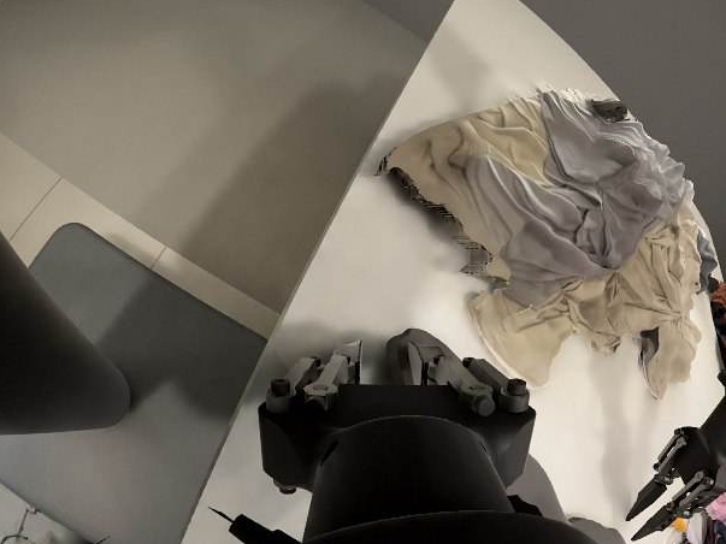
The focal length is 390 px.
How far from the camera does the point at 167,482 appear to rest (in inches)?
23.18

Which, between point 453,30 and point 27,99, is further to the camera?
point 27,99

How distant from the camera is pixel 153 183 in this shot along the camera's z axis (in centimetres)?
105.5

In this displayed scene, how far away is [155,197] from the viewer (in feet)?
3.43

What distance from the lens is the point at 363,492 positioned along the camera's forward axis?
63 millimetres

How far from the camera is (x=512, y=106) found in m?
0.36

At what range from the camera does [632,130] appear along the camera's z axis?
39.8 centimetres

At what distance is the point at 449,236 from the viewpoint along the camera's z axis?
0.31m

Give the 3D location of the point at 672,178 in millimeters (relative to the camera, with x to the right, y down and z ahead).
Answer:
(415, -125, 389)

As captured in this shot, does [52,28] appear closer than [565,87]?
No

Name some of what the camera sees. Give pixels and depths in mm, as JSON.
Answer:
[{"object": "grey garment", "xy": [523, 179], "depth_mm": 330}]

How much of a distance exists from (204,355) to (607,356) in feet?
2.28

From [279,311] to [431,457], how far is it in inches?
42.28

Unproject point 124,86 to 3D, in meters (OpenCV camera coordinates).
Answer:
(-0.876, -0.683, 1.111)

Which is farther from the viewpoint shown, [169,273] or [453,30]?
[169,273]

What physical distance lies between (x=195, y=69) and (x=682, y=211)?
1.59m

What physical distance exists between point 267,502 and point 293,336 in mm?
96

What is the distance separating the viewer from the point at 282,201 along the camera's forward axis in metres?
1.25
